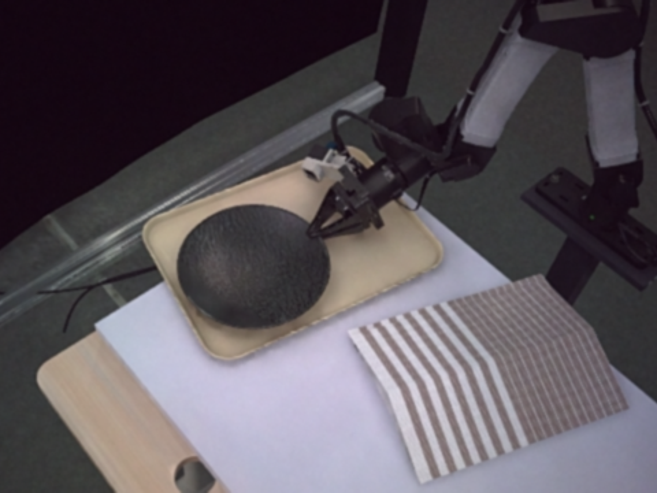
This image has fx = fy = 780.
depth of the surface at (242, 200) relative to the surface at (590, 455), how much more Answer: 19.4 centimeters
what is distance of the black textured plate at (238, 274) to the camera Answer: 106.1 centimeters
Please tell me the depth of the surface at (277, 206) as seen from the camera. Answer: 116.8 centimeters
